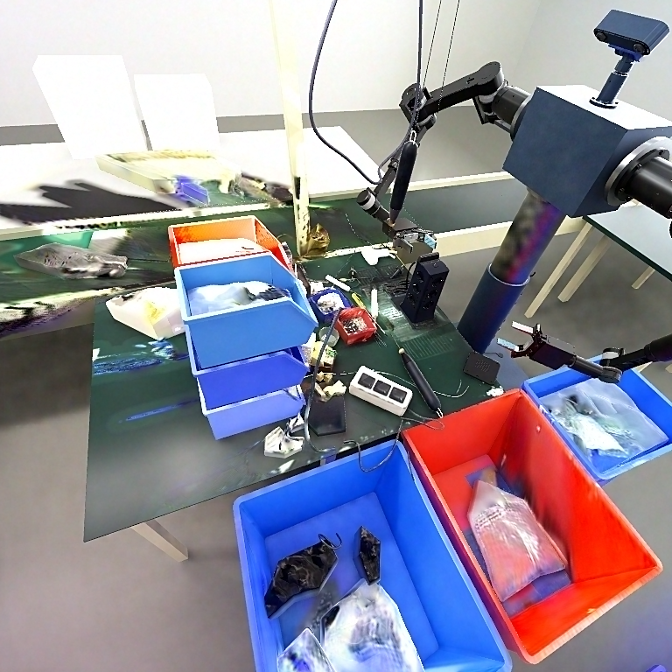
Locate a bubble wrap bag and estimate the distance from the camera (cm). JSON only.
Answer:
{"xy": [518, 556], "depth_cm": 112.8}

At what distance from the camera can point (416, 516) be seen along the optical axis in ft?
3.260

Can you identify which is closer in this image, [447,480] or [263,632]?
[263,632]

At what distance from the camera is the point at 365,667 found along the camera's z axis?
2.791ft

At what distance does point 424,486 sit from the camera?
1.070 meters

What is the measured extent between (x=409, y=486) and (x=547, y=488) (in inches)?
20.74

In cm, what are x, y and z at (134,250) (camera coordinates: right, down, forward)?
(-79.6, -33.7, 142.4)

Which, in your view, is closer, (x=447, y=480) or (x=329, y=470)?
(x=329, y=470)

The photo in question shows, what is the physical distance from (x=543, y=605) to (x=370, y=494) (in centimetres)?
57.0

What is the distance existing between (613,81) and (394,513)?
129.8 cm

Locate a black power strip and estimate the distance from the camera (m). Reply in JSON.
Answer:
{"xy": [430, 282], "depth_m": 1.146}

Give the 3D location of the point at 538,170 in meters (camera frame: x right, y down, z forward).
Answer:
(0.588, -0.482, 1.049)

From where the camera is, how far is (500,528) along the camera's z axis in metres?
1.173

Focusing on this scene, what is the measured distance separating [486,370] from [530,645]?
2.232 feet

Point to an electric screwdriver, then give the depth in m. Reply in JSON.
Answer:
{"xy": [400, 179], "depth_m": 0.911}

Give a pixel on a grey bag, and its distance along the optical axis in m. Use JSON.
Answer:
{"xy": [59, 259], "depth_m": 1.282}

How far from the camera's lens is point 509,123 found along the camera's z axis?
117.2 cm

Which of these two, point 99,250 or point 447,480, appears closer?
point 447,480

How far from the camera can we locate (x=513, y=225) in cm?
120.9

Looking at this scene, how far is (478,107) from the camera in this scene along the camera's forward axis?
4.165ft

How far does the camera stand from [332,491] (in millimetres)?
1088
